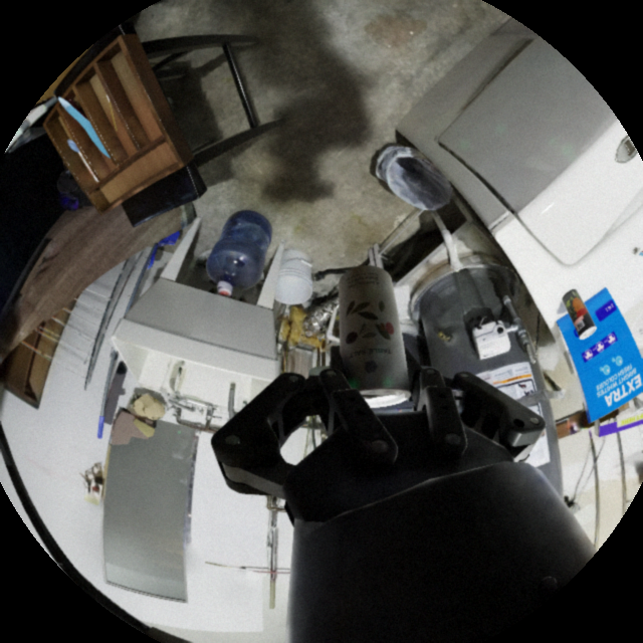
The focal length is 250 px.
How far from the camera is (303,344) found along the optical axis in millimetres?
1587

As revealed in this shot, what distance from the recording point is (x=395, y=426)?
0.280 ft

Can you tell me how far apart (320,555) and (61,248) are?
1.264 m

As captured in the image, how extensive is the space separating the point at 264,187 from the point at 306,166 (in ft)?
0.779

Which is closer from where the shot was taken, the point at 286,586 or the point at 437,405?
the point at 437,405

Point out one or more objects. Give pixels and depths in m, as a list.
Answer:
- blue plastic knife (101,148): 0.271 m
- black wooden stool (154,197): 0.418 m
- blue water jug (252,240): 1.069 m
- brown wooden tray (147,142): 0.299 m

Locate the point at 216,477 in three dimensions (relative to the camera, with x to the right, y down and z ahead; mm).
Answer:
(-500, 744, 943)

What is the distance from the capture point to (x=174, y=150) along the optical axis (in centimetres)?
30.6

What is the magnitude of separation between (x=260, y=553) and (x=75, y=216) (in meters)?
1.774

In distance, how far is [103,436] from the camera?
75.6 cm

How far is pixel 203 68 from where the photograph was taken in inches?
21.27

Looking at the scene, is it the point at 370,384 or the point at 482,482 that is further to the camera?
the point at 370,384

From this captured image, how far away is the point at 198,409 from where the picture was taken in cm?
107.5

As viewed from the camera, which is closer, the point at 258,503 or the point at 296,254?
the point at 258,503

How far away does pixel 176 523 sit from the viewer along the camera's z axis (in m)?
0.735

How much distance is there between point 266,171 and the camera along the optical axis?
100.2 centimetres

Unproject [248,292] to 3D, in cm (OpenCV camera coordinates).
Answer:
(-47.6, -18.7, 156.3)

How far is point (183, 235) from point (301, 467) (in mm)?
1606
